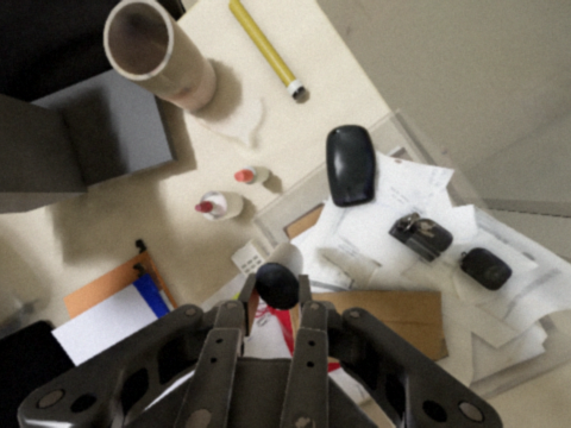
the glue bottle at column 233, row 205 horizontal side vs hand: left
fingertip line-up move for the yellow rod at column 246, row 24: left: 61 mm; up: 297 mm
the yellow rod forward distance from tips along the gripper's axis: 223 mm
